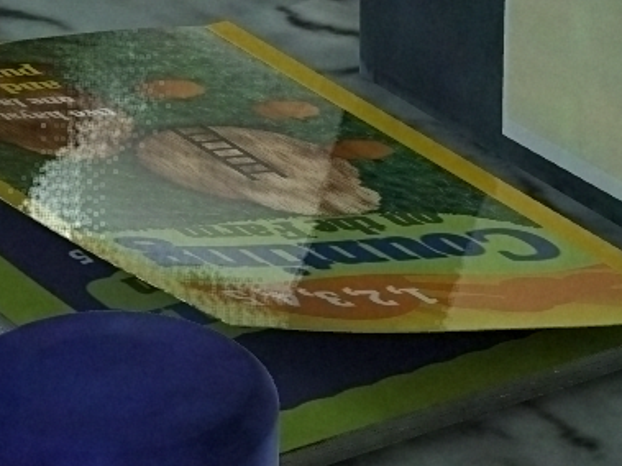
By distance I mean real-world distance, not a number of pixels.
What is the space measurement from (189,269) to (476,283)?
0.067m

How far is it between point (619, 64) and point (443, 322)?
10.2 cm

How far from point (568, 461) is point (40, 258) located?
0.130 m

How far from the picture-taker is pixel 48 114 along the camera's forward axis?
73.7 centimetres

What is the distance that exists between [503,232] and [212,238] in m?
0.074

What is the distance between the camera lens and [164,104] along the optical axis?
0.756 m

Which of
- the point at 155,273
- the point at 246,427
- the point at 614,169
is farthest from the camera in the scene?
the point at 614,169

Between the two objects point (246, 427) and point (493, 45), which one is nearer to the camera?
point (246, 427)

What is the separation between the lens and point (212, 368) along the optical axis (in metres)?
0.380

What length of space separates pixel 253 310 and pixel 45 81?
15.9cm

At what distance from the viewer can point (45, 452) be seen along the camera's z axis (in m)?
0.363

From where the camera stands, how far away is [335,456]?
631 mm

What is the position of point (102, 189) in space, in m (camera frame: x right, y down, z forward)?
(-0.045, -0.009, 0.690)

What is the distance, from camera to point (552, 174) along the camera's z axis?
2.457 feet

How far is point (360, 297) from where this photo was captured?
2.122 ft

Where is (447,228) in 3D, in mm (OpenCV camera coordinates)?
(30, -1, 704)

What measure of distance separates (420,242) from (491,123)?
0.259 feet

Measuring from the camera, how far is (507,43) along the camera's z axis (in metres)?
0.749

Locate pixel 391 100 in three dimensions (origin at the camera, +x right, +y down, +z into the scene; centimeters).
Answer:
(2.0, -3.3, 79.4)

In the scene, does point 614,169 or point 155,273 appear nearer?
point 155,273

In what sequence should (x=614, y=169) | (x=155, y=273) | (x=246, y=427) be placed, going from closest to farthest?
(x=246, y=427) → (x=155, y=273) → (x=614, y=169)

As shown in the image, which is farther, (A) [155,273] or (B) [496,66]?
(B) [496,66]

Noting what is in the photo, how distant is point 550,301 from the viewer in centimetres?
67.0
